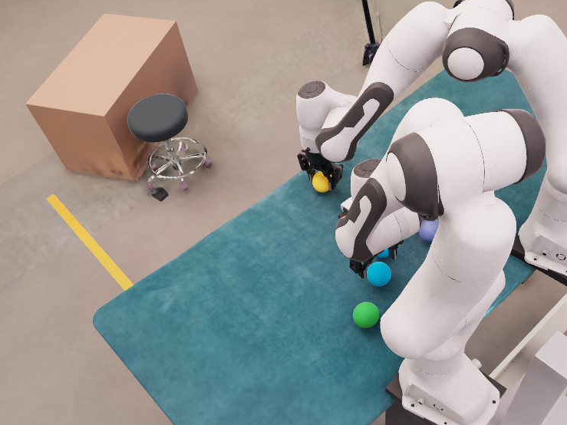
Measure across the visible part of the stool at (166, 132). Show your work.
Actual size: about 44.8 cm
Opposite edges: (154, 94), (184, 190)
Apparent size = sqrt((184 - 154)^2 + (190 - 94)^2) = 101 px
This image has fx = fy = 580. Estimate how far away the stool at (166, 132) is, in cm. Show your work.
Distance from the camera = focal length * actual size / apparent size = 580 * 44.8 / 101 = 257.3 cm
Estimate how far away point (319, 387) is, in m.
1.35
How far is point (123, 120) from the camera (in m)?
2.61
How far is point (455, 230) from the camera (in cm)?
79.1
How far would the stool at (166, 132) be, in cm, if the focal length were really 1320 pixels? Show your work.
Distance from the camera = focal length * actual size / apparent size = 1320 * 44.8 / 101 = 585.5 cm
